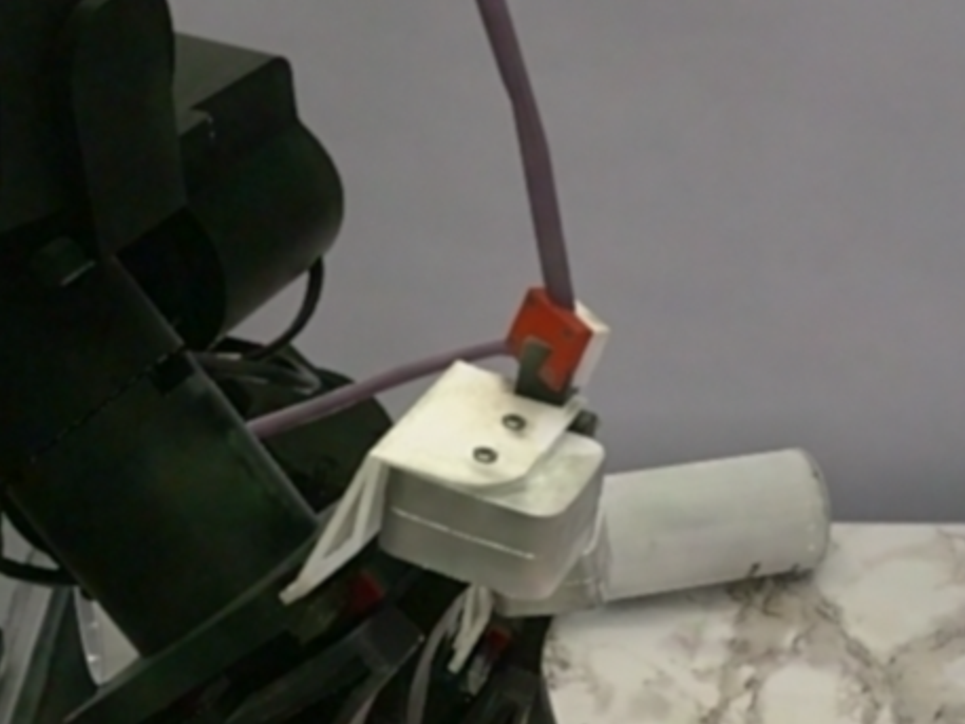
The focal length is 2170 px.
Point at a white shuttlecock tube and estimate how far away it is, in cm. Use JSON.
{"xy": [742, 507], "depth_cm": 115.0}
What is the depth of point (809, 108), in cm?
117.8
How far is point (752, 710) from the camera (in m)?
1.078
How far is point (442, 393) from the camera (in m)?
0.503
